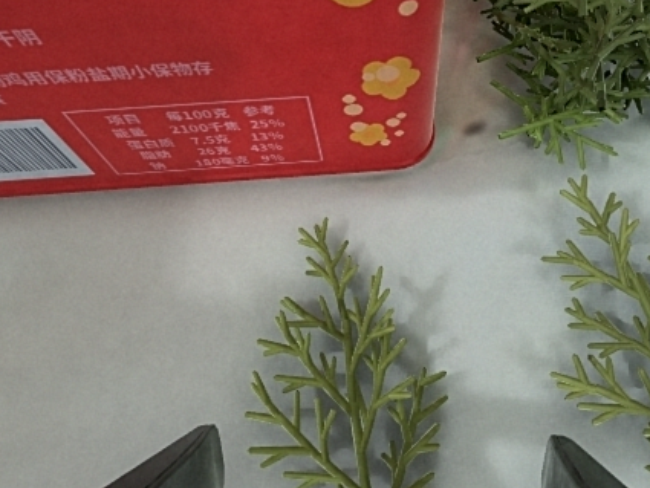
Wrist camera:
**Question:** I need to know: is the spot at 178,447 nearer the camera than the spot at 343,291 is?
[1] Yes
[2] No
**Answer:** [1] Yes

**Question:** Range to the spot at 302,121?
[1] 0.237 m
[2] 0.144 m
**Answer:** [2] 0.144 m

**Question:** I want to know how far the bushy green sprig at 600,13 is from the camera.
[1] 0.092 m
[2] 0.140 m
**Answer:** [2] 0.140 m

